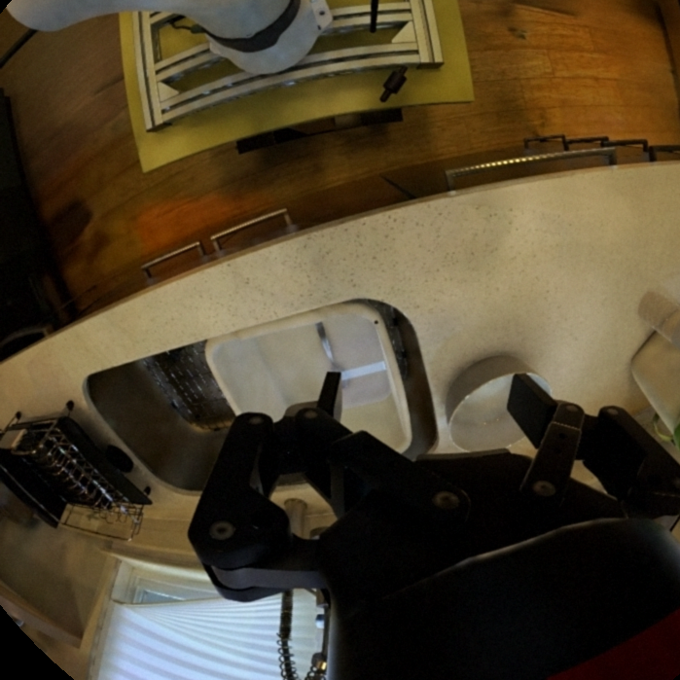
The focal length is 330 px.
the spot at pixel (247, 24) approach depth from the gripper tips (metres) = 0.126
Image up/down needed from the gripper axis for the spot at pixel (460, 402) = down
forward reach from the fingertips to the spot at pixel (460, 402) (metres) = 0.244
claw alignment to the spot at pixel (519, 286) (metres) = right: 0.188 / up: 0.007
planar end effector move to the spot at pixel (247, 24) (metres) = left: 0.149 / up: 0.297
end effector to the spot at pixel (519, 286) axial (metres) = 0.281
